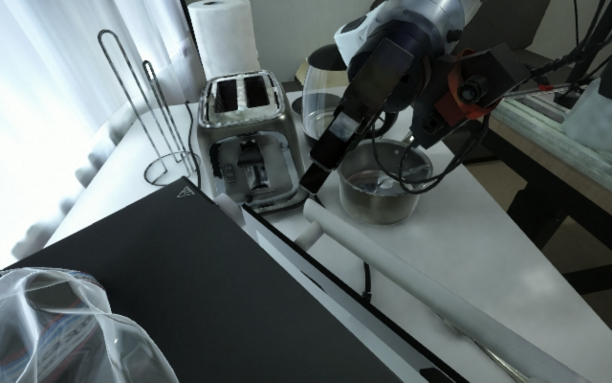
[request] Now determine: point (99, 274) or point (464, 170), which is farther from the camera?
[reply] point (464, 170)
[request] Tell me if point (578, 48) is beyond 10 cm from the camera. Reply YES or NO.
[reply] YES
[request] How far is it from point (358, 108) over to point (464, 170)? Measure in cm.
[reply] 45.1 cm
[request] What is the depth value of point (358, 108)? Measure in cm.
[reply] 19.9 cm
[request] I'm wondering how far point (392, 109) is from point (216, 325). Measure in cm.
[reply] 25.2 cm
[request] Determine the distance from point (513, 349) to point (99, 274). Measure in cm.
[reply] 25.4 cm
